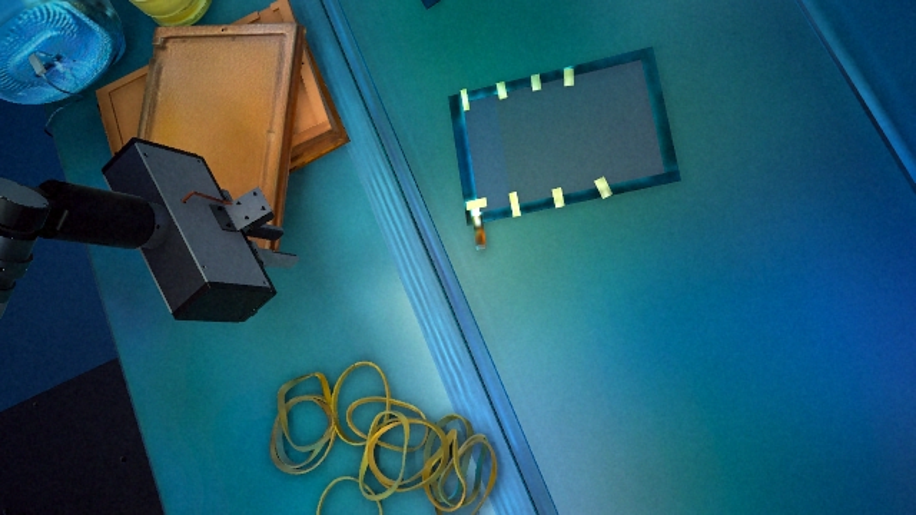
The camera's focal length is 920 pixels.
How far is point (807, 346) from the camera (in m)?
0.830
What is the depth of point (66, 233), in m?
0.643
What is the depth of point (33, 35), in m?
0.968
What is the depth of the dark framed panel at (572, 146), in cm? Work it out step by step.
Actual span ≈ 21.6 cm
Edge pixels: (459, 172), (669, 124)
Span in the image = sqrt((669 - 459)^2 + (172 - 124)^2) = 215 px
Distance from the camera = focal length * actual span / span in the image = 920 * 21.6 / 215 = 92.4 cm
